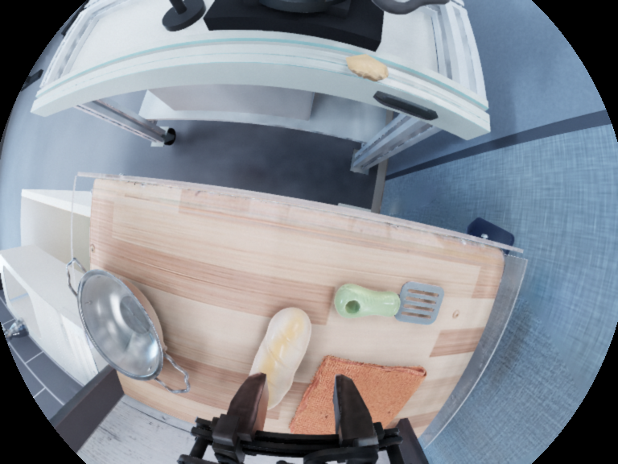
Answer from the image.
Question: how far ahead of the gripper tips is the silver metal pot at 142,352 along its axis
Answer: 24 mm

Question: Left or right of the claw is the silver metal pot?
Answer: left

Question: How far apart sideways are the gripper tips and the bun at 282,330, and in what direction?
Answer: left by 10 mm

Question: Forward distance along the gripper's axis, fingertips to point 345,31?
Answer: 41 mm

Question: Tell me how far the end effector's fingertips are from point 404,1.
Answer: 424 mm

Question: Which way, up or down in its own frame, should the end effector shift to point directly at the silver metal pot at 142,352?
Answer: down

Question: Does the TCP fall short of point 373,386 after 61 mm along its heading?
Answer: no

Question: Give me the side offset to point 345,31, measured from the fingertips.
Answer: right by 35 mm

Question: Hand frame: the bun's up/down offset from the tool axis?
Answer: up by 32 mm

